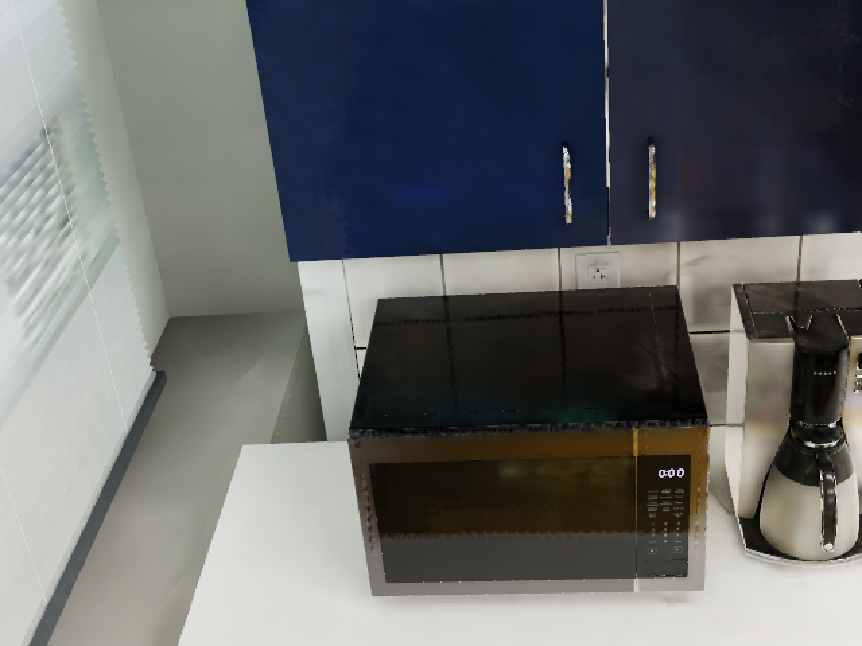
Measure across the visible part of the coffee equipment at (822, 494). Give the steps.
True size ≈ 13.7 cm
Opposite edges: (765, 487), (857, 499)
Apparent size = √((857 − 765)² + (499 − 487)²) = 93 px
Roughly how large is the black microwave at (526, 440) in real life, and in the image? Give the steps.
True size ≈ 50.8 cm
Opposite edges: (347, 444), (709, 437)
Apparent size = √((709 − 347)² + (444 − 437)²) = 362 px
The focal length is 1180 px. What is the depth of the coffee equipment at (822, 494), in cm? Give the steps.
Depth = focal length × true size ÷ apparent size = 1180 × 13.7 ÷ 93 = 173.8 cm
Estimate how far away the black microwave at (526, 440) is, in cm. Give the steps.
Depth = focal length × true size ÷ apparent size = 1180 × 50.8 ÷ 362 = 165.6 cm
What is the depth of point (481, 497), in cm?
172.1
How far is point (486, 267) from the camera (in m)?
2.041
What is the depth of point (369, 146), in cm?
154.5
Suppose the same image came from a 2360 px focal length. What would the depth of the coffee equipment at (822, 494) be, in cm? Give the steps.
Depth = focal length × true size ÷ apparent size = 2360 × 13.7 ÷ 93 = 347.7 cm
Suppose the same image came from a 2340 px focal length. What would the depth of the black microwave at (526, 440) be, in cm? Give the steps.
Depth = focal length × true size ÷ apparent size = 2340 × 50.8 ÷ 362 = 328.4 cm
